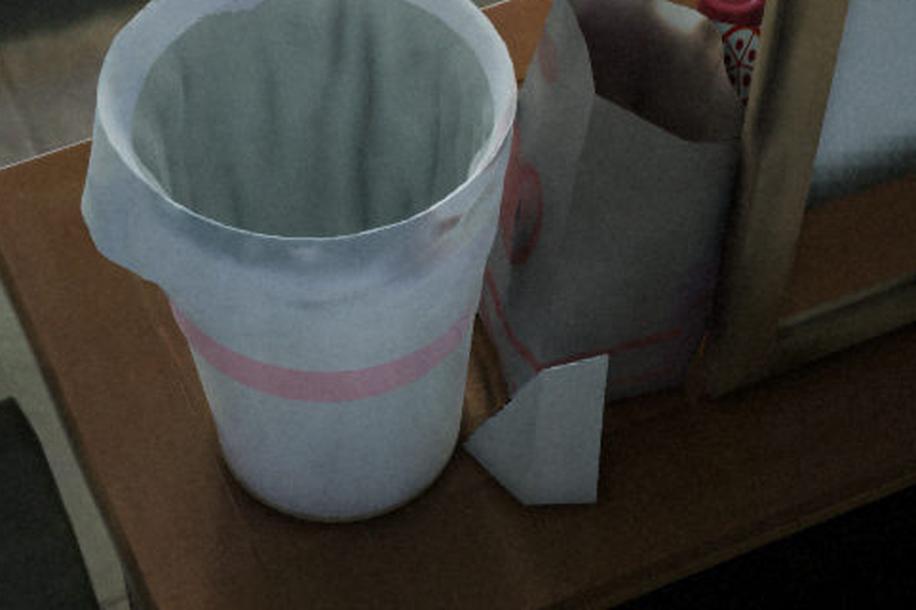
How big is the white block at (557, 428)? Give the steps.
True span ≈ 7.9 cm
Edges: (484, 422), (600, 432)
Span in pixels = √((600 − 484)² + (432 − 422)²) = 116 px
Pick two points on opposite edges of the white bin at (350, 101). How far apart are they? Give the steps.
True span ≈ 23.3 cm
Edges: (84, 188), (486, 257)
Span in pixels = √((486 − 84)² + (257 − 188)²) = 408 px
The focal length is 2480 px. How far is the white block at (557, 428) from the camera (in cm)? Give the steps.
Distance = focal length × true span ÷ span in pixels = 2480 × 7.9 ÷ 116 = 168.9 cm
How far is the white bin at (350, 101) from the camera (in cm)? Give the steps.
Distance = focal length × true span ÷ span in pixels = 2480 × 23.3 ÷ 408 = 141.6 cm
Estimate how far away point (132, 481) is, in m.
1.63
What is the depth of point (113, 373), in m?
1.69
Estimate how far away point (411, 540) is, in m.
1.60
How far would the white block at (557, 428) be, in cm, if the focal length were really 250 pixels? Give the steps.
Distance = focal length × true span ÷ span in pixels = 250 × 7.9 ÷ 116 = 17.0 cm
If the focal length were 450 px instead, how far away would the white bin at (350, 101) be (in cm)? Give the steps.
Distance = focal length × true span ÷ span in pixels = 450 × 23.3 ÷ 408 = 25.7 cm
